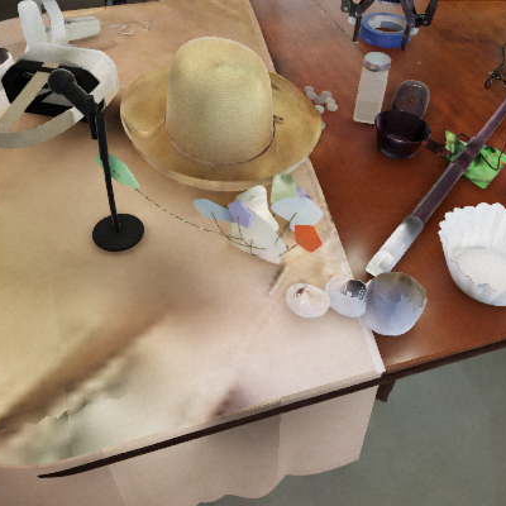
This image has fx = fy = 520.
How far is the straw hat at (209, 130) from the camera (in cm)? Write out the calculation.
Physical size: about 21.1 cm
Edges: (171, 178), (264, 65)
Size in the image = sqrt((264 - 171)^2 + (178 - 65)^2) = 146 px
Distance = focal length * physical size / size in the image = 520 * 21.1 / 146 = 75.2 cm
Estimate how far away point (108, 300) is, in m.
0.64
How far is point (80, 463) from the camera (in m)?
0.51
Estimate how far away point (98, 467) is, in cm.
52.4
